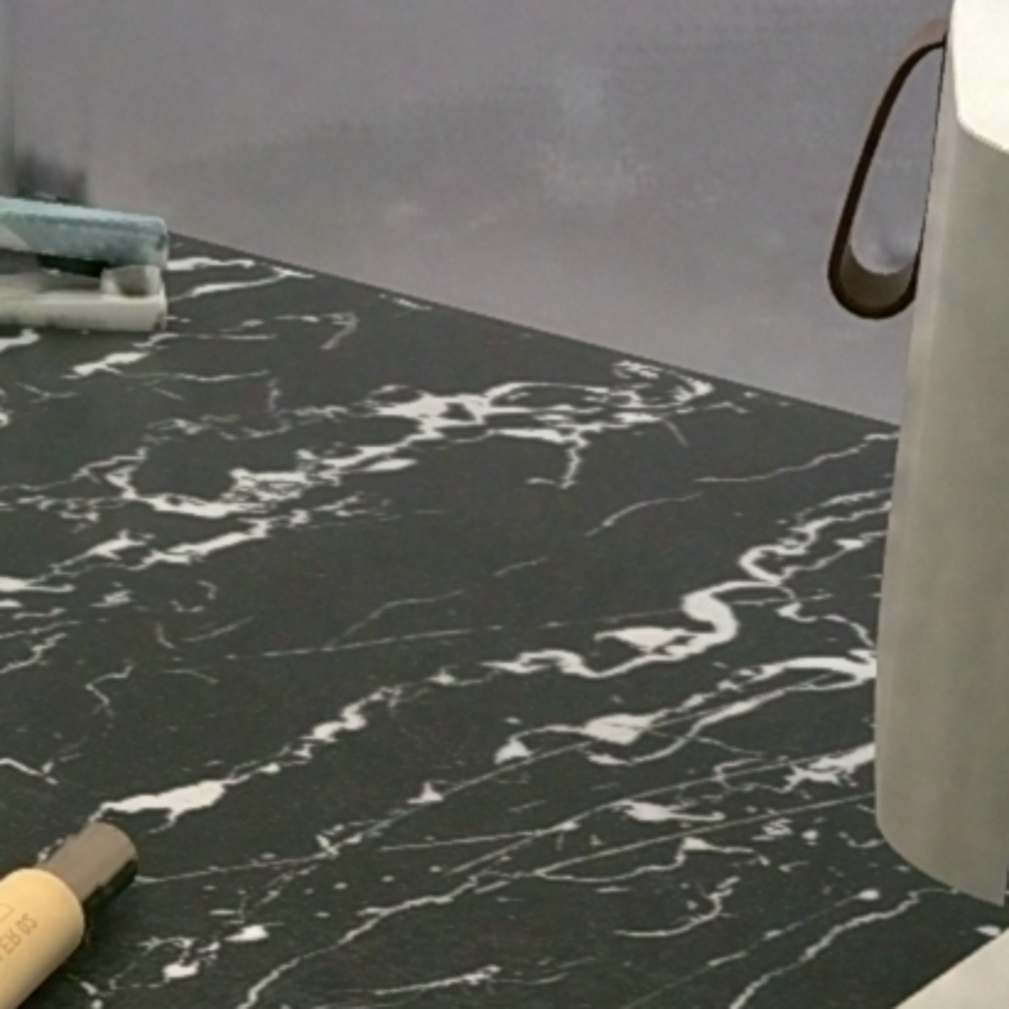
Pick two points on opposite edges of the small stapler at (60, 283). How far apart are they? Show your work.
Actual size ≈ 3.6 cm
Opposite edges: (59, 328), (63, 206)
Size in pixels = √((63 − 59)² + (328 − 206)²) = 122 px
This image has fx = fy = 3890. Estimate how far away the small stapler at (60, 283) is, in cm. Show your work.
Depth = focal length × actual size / size in pixels = 3890 × 3.6 / 122 = 114.8 cm
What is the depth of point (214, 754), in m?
0.837
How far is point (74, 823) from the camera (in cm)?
79.9
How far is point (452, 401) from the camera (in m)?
1.091
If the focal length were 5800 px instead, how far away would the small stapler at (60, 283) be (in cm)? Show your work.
Depth = focal length × actual size / size in pixels = 5800 × 3.6 / 122 = 171.1 cm
